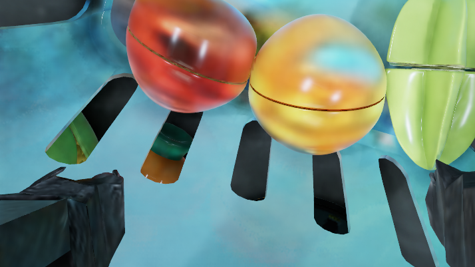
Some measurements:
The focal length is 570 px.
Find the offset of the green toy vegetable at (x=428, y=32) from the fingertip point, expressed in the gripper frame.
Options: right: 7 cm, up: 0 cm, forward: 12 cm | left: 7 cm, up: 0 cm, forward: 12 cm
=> right: 7 cm, up: 0 cm, forward: 12 cm
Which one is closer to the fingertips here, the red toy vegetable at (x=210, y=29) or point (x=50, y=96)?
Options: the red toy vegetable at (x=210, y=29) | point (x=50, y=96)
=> the red toy vegetable at (x=210, y=29)
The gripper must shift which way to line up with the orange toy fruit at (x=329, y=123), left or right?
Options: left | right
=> right
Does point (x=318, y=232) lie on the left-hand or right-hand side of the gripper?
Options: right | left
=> right
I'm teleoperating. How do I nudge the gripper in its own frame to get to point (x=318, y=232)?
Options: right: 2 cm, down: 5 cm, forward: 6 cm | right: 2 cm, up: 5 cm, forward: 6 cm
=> right: 2 cm, down: 5 cm, forward: 6 cm
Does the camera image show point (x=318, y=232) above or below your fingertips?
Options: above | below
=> below
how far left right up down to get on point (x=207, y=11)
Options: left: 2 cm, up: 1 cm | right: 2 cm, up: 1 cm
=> left: 2 cm, up: 1 cm
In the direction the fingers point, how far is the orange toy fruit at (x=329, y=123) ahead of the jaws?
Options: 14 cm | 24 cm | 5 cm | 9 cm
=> 9 cm
